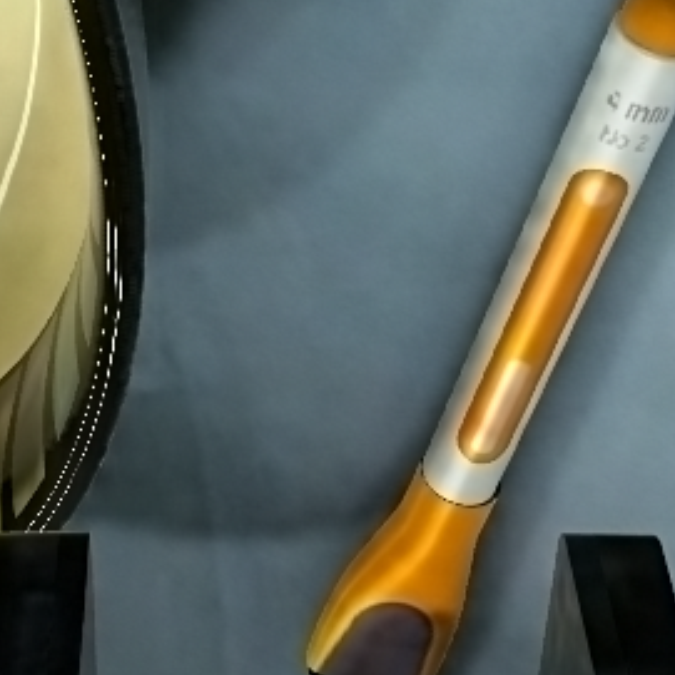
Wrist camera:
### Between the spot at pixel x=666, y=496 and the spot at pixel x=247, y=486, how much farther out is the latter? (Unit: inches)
1.5 in

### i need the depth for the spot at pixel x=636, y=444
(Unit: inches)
9.0 in

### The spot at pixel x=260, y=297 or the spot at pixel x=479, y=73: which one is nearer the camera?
the spot at pixel x=479, y=73

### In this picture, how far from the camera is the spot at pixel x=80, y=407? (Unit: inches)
7.7 in

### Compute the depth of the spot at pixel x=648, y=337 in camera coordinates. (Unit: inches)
8.6 in

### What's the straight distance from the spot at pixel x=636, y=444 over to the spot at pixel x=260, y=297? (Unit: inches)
2.1 in

